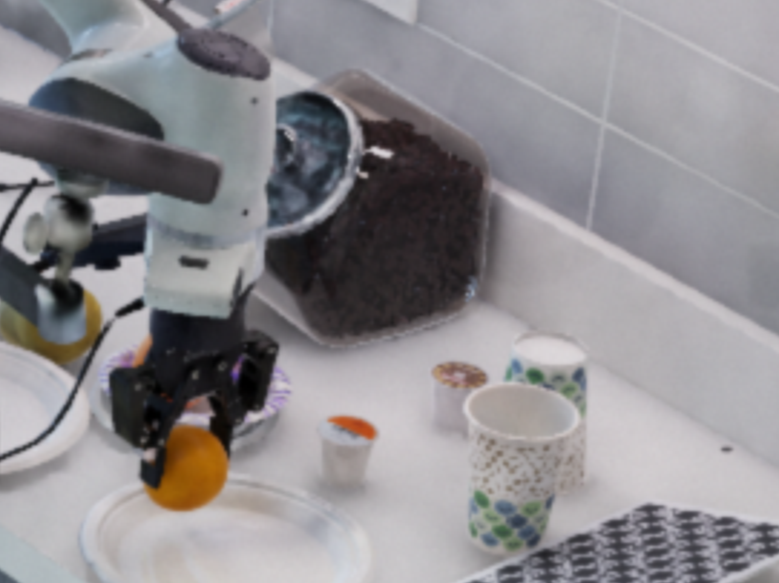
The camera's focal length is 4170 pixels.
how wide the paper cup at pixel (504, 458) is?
around 0.07 m

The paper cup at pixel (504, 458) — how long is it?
around 0.13 m

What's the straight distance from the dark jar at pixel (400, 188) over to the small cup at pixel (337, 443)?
around 0.29 m

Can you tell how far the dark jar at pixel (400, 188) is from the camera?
around 3.44 m

